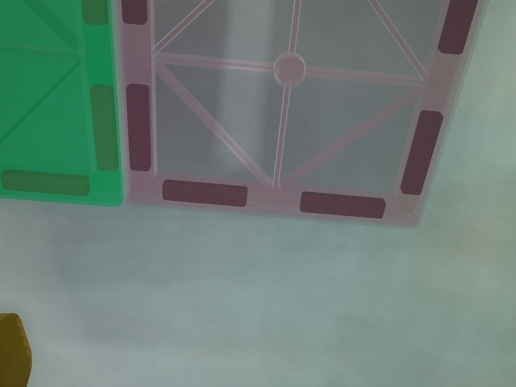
Distance from the fingertips to the surface at (414,287): 6.5 centimeters.
The approach depth from the fingertips to the surface at (290,329) is about 4.4 centimeters.
For a straight-on approach to the surface at (481,129), shift the end effector 4.9 centimeters right and 2.3 centimeters up.
From where the picture was taken, the surface at (481,129) is about 12.0 centimeters away.
